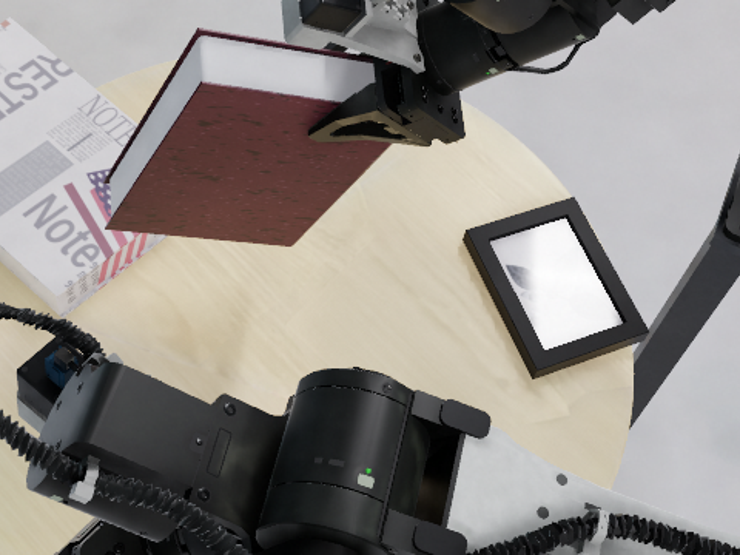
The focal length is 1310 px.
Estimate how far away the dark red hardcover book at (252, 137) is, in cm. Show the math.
True span ≈ 18.0 cm
Edges: (137, 127), (386, 150)
Apparent span = √((386 − 137)² + (150 − 127)²) = 250 px
Depth = focal length × true span ÷ apparent span = 1310 × 18.0 ÷ 250 = 94.3 cm
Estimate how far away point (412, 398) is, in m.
0.51
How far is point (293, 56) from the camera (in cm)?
86.5
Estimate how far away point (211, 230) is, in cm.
102.3
